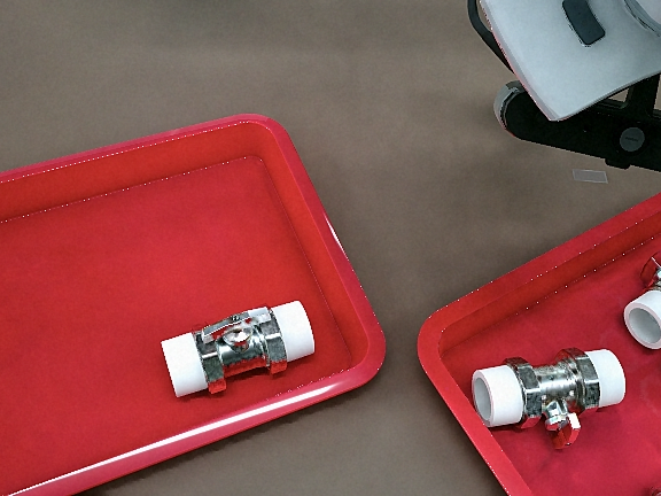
Measured from the camera, the point at (401, 396) is 21 inches away.
In this image, the depth of the point at (546, 447) is roughly 21 inches.
Measured from the camera, the point at (397, 485) is 20 inches away.
